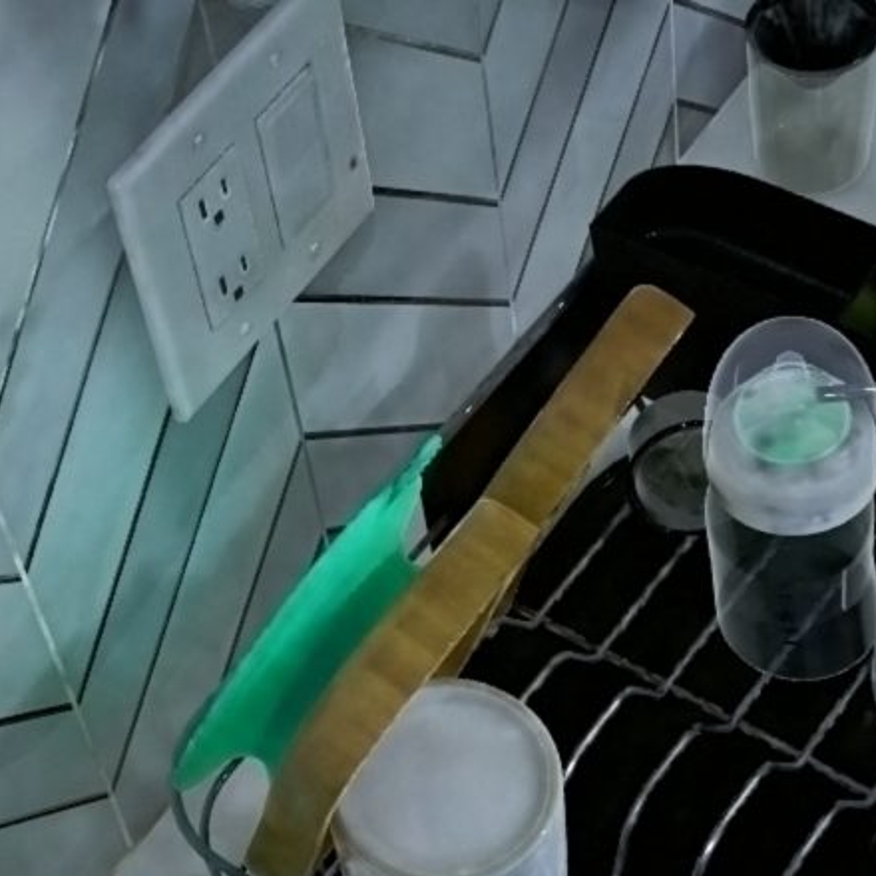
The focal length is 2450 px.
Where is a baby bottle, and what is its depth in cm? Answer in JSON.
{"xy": [819, 600], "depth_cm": 91.3}
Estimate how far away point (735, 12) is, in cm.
121.6
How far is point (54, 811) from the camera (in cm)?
95.4
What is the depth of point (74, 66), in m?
0.781
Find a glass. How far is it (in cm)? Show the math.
Position in the image: (823, 120)
Edge pixels: (752, 118), (874, 118)
Size in the image = 874 - 752 = 122 px
Real size ≈ 5.7 cm
Depth = focal length * real size / size in the image = 2450 * 5.7 / 122 = 114.5 cm
